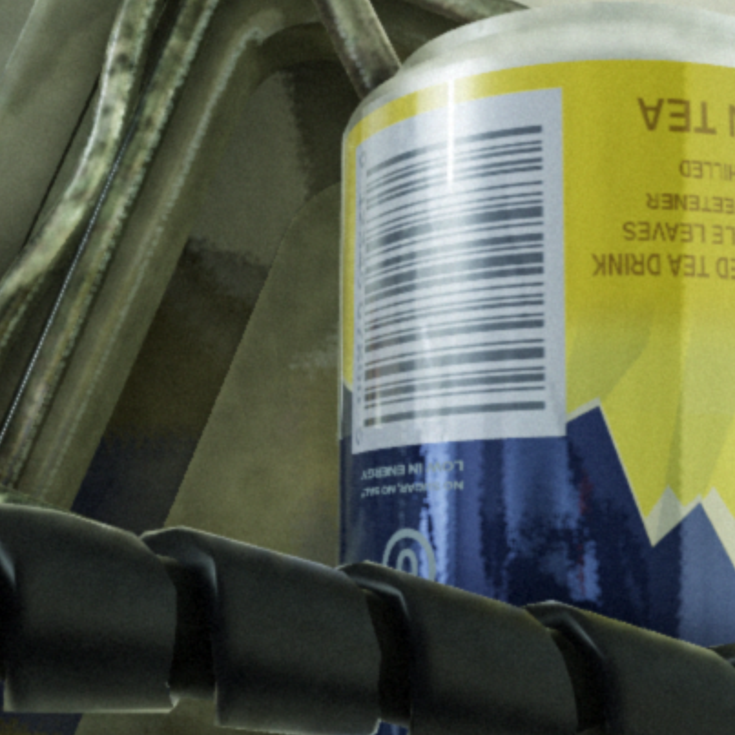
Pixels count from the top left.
is the point at <186, 613> more distant from the lens than the point at <61, 146>
Yes or no?
Answer:
No
is the point at <188, 41> more distant from the lens than the point at <101, 540>
Yes or no?
Answer:
Yes
is the point at <53, 495> more distant from the lens than the point at <544, 39>
Yes or no?
Answer:
Yes
